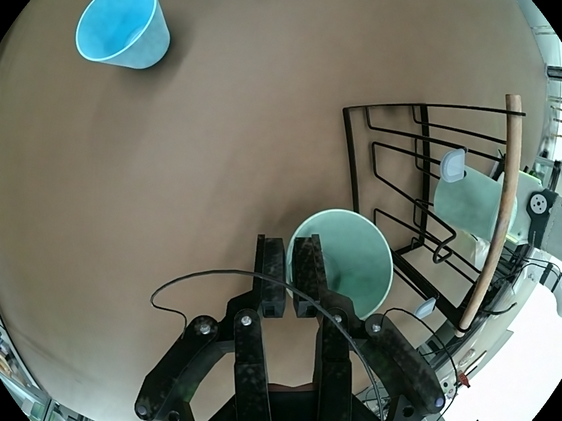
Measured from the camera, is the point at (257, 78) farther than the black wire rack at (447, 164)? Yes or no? Yes.
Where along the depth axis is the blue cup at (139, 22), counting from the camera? 14.5 cm.
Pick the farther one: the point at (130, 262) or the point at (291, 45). The point at (130, 262).
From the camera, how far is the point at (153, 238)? 25.0 cm.
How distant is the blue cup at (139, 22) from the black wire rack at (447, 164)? 30.6 cm.
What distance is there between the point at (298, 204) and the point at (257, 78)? 15.3 cm.
